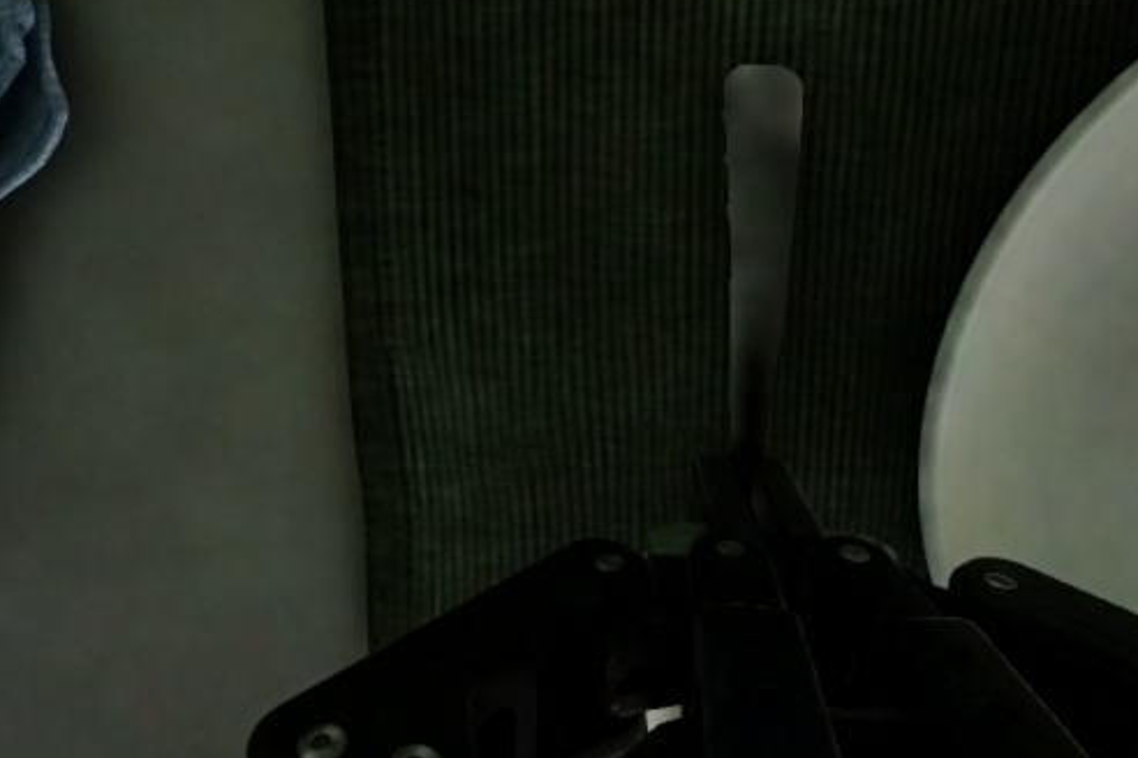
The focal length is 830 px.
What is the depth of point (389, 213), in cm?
17.9
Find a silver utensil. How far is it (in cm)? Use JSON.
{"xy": [776, 105], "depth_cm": 15.4}
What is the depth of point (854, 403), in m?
0.19
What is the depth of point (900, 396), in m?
0.19
